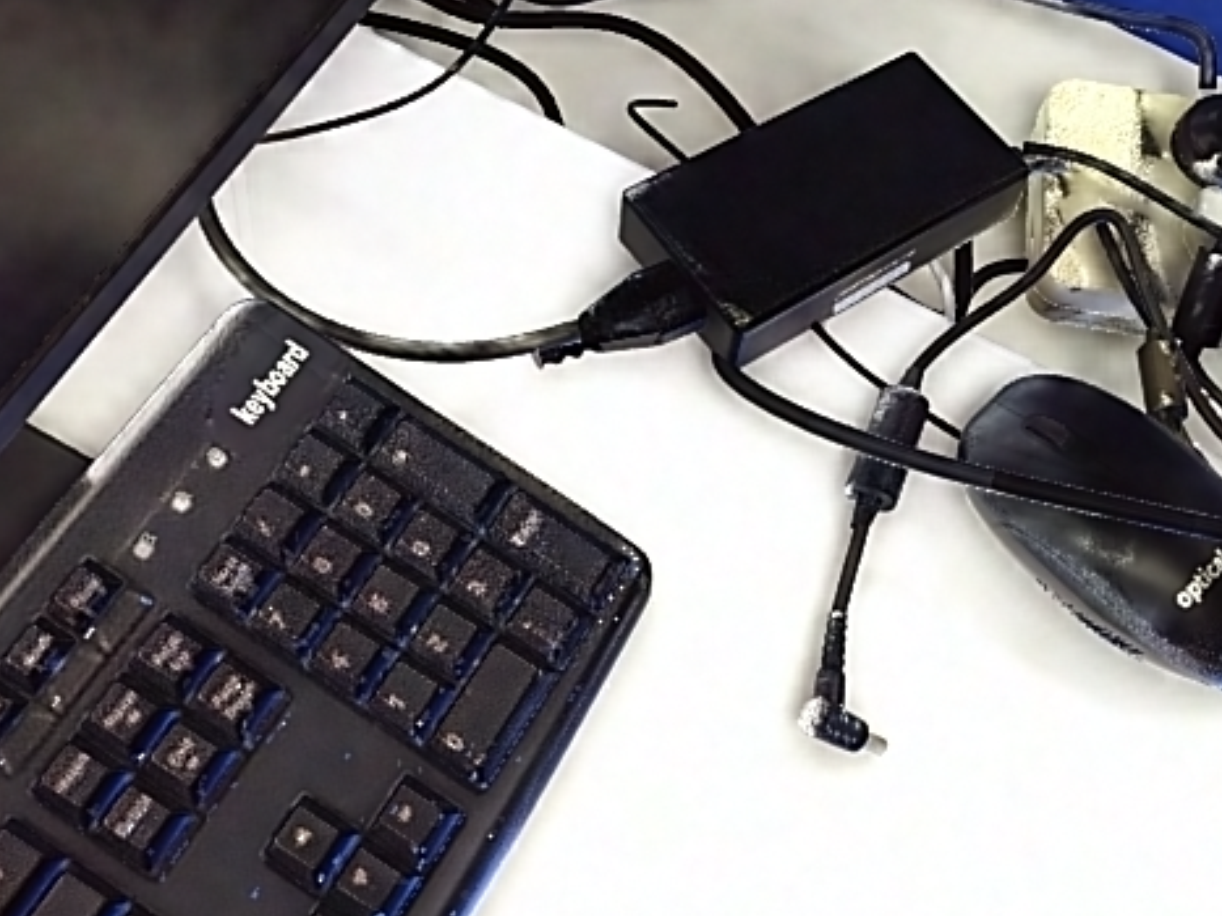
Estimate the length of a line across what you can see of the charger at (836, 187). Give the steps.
Physical size ≈ 6.7 cm
Edges: (792, 107), (892, 285)
Size in pixels = √((892 − 792)² + (285 − 107)²) = 204 px
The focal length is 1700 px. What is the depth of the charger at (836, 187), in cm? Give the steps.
Distance = focal length × physical size / size in pixels = 1700 × 6.7 / 204 = 55.8 cm
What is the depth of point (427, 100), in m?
0.575
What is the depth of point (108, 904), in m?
0.421
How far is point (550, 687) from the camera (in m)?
0.468
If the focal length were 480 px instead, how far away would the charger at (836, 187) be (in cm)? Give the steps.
Distance = focal length × physical size / size in pixels = 480 × 6.7 / 204 = 15.8 cm
